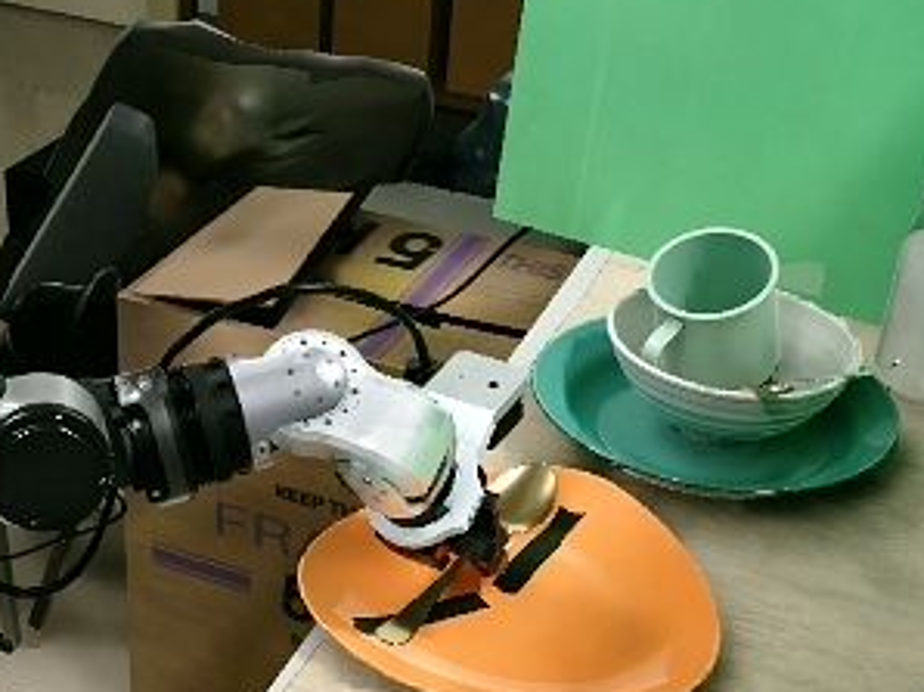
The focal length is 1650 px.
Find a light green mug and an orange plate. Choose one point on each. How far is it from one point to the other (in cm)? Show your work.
Light green mug: pixel (696, 287), depth ≈ 116.0 cm
Orange plate: pixel (550, 634), depth ≈ 94.5 cm
Offset across the image ≈ 26.0 cm
Depth offset = 116.0 - 94.5 = 21.5 cm
Distance = √(offset across the image² + depth offset²) = √(26.0² + 21.5²) = 33.7 cm
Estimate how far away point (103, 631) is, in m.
2.134
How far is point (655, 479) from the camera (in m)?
1.066
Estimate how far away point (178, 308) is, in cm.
167.7
